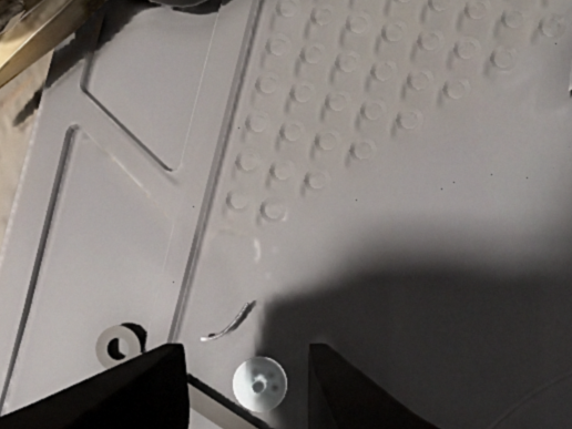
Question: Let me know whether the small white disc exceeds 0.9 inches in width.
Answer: no

